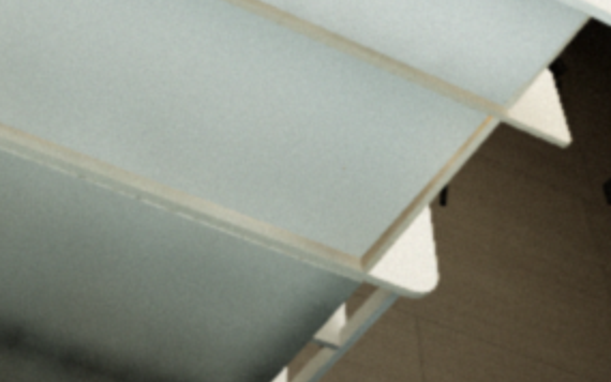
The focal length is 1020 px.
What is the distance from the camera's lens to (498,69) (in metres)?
0.984

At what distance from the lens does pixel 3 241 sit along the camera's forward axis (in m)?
1.125

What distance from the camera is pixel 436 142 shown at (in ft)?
3.467

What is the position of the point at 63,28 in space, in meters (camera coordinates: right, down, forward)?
(-0.231, -0.155, 0.953)

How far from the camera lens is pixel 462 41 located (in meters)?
0.960

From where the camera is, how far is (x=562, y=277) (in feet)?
7.822

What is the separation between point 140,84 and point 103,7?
9.5cm

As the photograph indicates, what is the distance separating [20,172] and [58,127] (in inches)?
2.58

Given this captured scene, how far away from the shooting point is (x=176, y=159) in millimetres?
1072

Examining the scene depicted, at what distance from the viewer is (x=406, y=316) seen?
202.8 cm

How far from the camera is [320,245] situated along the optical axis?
1.162 metres

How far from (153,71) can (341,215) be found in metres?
0.277

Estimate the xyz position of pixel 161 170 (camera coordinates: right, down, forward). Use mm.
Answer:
(-154, -22, 1083)

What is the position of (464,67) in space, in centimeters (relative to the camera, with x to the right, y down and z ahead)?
(14.8, -11.6, 98.1)

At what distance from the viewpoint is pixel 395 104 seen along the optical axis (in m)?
1.021

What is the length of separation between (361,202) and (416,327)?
0.952 m
